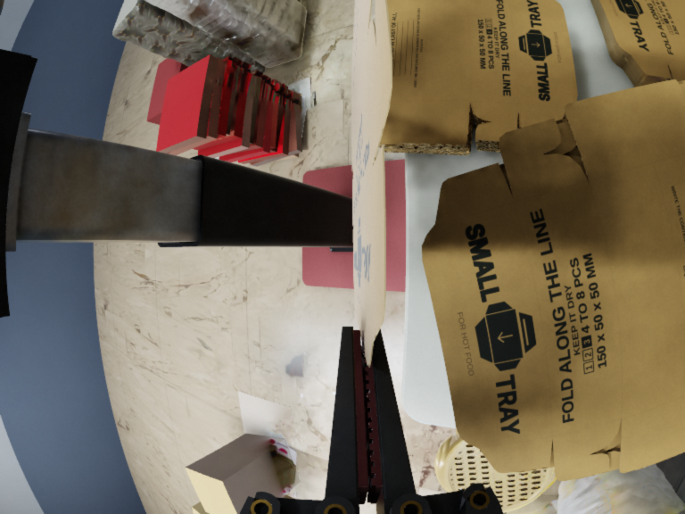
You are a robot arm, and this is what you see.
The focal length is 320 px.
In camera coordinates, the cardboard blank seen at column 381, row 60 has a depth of 6.2 centimeters.
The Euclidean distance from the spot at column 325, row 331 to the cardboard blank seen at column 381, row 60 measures 127.4 centimeters.
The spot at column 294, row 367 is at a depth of 136.6 centimeters.
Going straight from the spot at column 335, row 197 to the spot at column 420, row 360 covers 61.8 centimeters.
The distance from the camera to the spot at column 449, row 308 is 18.8 centimeters.
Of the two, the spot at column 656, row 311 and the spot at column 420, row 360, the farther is the spot at column 420, row 360.
